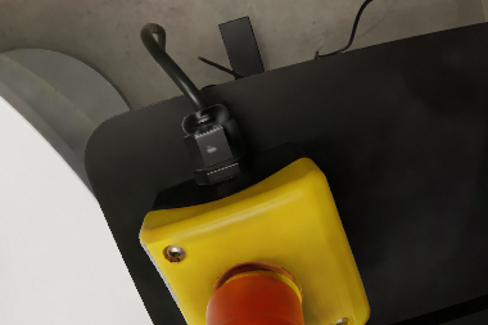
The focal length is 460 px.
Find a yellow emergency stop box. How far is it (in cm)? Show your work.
Pixel: (276, 188)
Endpoints: (154, 263), (333, 201)
Apparent size = √((333 - 154)² + (263 - 201)²) = 189 px
Actual size ≈ 7.2 cm
Distance from the camera = focal length × actual size / apparent size = 460 × 7.2 / 189 = 17.5 cm
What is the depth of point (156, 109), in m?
0.205
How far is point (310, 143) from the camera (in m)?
0.209
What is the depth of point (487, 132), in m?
0.203
